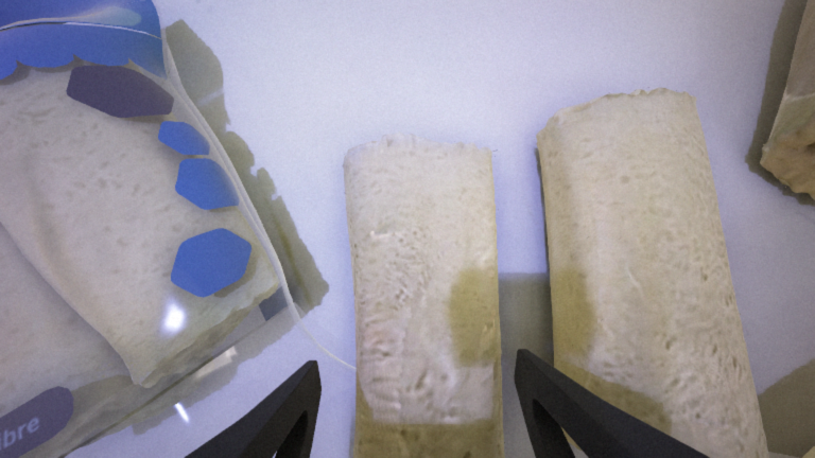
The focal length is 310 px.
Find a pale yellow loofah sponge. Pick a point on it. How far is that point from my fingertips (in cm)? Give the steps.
Where the fingertips would meet: at (416, 369), depth ≈ 10.6 cm
Pale yellow loofah sponge: at (449, 243), depth ≈ 11.5 cm
Ahead = object depth - fingertip depth = 11.5 - 10.6 = 0.9 cm
Right of the fingertips ≈ 1.2 cm
Down from the fingertips ≈ -4.3 cm
Straight-line distance = √(ahead² + right² + down²) = √(0.9² + 1.2² + (-4.3)²) = 4.6 cm
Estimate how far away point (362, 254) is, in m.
0.12
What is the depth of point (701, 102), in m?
0.16
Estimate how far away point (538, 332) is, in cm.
14.8
